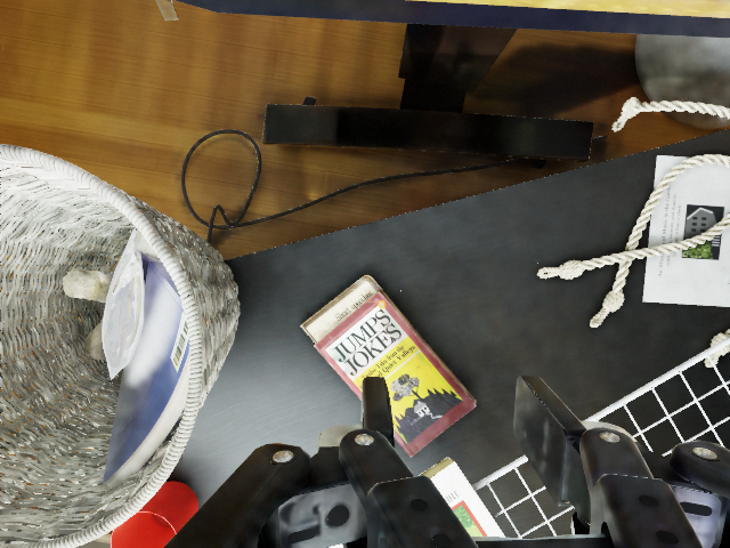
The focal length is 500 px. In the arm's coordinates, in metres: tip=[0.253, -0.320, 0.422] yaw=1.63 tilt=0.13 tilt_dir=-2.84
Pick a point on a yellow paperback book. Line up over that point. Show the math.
Yellow paperback book: pixel (422, 405)
Going straight down, the gripper lands at: (391, 285)
Error right in the picture ≈ 0.038 m
Error up in the picture ≈ -0.140 m
Picture right, in the arm's axes = (cos(yaw), sin(yaw)) = (cos(1.63), sin(1.63)) = (-0.059, 0.998)
Picture up, in the arm's axes = (-sin(yaw), cos(yaw)) = (-0.998, -0.059)
Move = error right × picture right + error up × picture up = 0.038 × (-0.059, 0.998) + (-0.140) × (-0.998, -0.059) = (0.137, 0.046) m
New position = tip + move = (0.253, -0.320) + (0.137, 0.046) = (0.390, -0.274) m
Distance to move = √(0.137² + 0.046²) = 0.145 m
Lined up before moving (within 0.02 m)? 0.145 ≥ 0.02, so no
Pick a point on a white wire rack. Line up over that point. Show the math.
White wire rack: pixel (630, 397)
Going straight down, the gripper lands at: (391, 285)
Error right in the picture ≈ 0.198 m
Error up in the picture ≈ -0.079 m
Picture right, in the arm's axes = (cos(yaw), sin(yaw)) = (cos(1.63), sin(1.63)) = (-0.059, 0.998)
Picture up, in the arm's axes = (-sin(yaw), cos(yaw)) = (-0.998, -0.059)
Move = error right × picture right + error up × picture up = 0.198 × (-0.059, 0.998) + (-0.079) × (-0.998, -0.059) = (0.067, 0.202) m
New position = tip + move = (0.253, -0.320) + (0.067, 0.202) = (0.320, -0.118) m
Distance to move = √(0.067² + 0.202²) = 0.213 m
Lined up before moving (within 0.02 m)? 0.213 ≥ 0.02, so no
